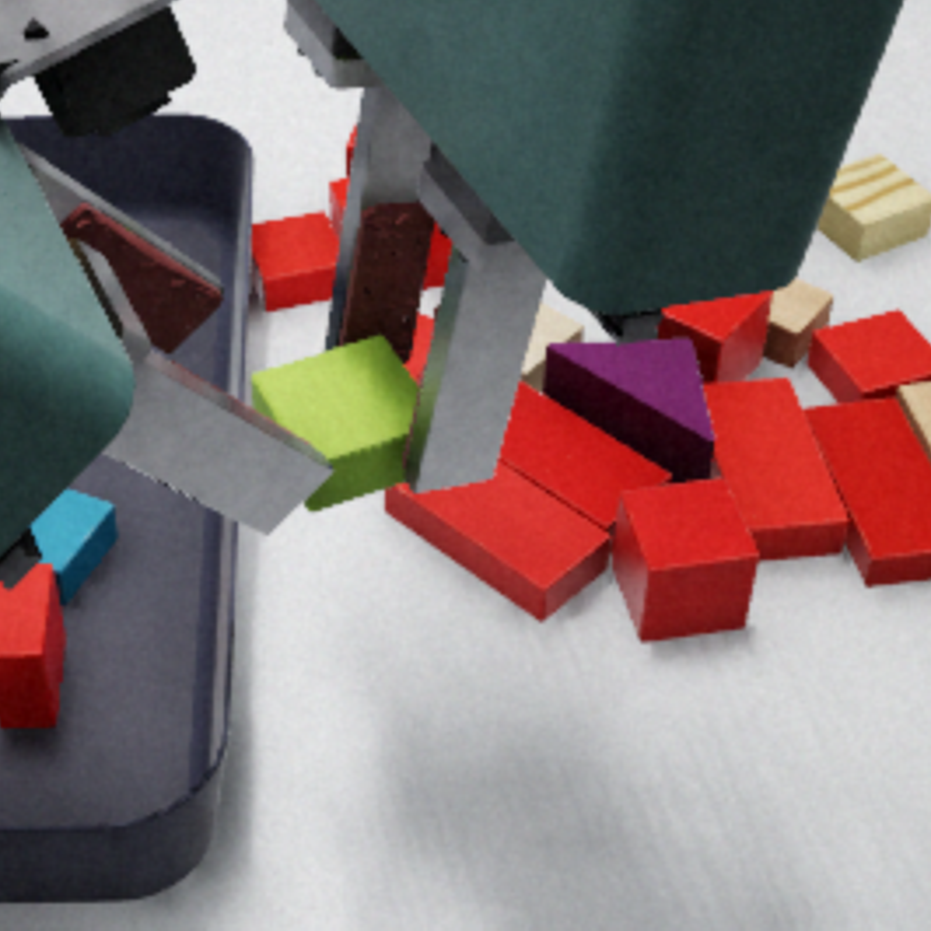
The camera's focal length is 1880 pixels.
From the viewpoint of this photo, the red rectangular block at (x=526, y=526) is 20 in away.
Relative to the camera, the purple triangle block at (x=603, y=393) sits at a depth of 21 in.
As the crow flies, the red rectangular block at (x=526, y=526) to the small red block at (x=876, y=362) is 5 in.
